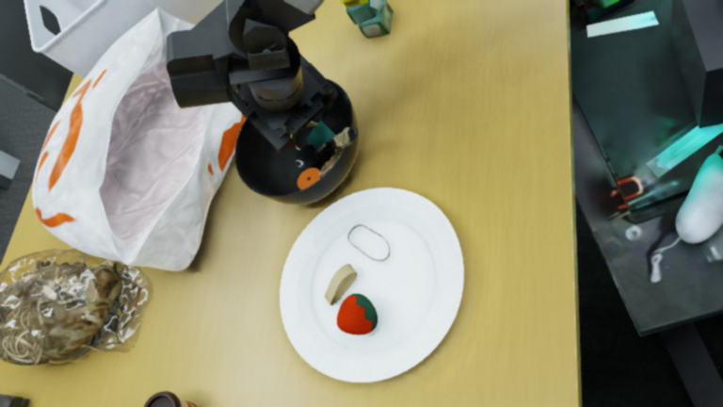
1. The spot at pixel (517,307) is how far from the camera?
approx. 0.577 m
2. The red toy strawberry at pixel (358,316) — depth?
approx. 0.599 m
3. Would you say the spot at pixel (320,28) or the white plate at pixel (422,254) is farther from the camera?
the spot at pixel (320,28)
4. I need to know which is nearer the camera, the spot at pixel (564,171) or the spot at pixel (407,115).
the spot at pixel (564,171)
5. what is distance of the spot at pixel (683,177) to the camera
approx. 0.677 m
